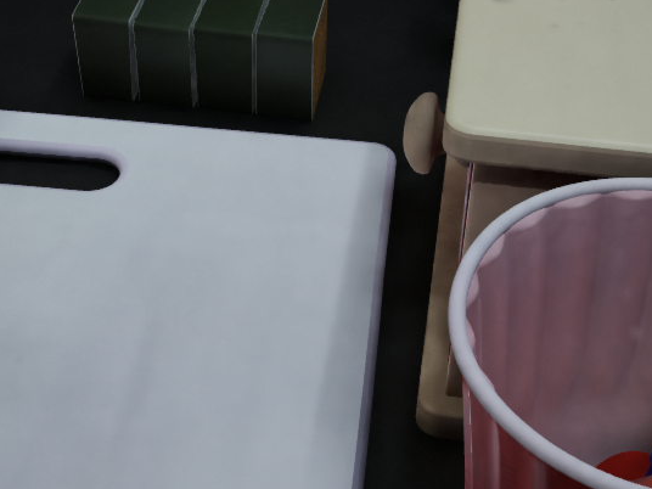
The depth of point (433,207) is 498 mm.
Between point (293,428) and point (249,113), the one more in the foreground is point (293,428).
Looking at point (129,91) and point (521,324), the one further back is point (129,91).
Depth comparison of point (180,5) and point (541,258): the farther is point (180,5).
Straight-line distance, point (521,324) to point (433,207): 165 mm.
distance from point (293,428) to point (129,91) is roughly 183 mm
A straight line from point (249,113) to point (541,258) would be 227 mm long.
